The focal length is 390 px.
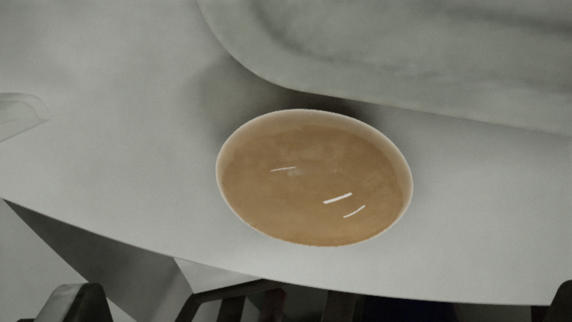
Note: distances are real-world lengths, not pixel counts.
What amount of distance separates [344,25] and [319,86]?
0.74 inches

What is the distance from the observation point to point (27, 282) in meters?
0.59

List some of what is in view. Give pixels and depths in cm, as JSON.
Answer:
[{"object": "egg", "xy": [338, 176], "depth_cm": 10.6}]

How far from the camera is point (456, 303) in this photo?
3.694 ft

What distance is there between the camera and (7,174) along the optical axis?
0.19 meters

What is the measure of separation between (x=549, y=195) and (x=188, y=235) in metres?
0.15

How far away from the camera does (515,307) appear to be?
1.16 metres

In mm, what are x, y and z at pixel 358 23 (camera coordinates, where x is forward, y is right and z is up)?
(106, 20, 38)

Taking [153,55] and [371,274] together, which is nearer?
[153,55]

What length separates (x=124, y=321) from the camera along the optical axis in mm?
683

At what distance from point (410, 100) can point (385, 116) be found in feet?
0.12

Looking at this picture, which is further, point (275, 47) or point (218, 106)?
point (218, 106)

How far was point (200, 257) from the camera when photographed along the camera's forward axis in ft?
0.63

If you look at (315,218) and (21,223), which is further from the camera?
(21,223)

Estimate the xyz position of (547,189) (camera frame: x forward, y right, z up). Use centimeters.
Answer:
(14.0, 9.5, -1.0)

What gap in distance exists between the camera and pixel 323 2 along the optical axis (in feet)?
0.36

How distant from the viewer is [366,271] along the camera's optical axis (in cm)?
17.8
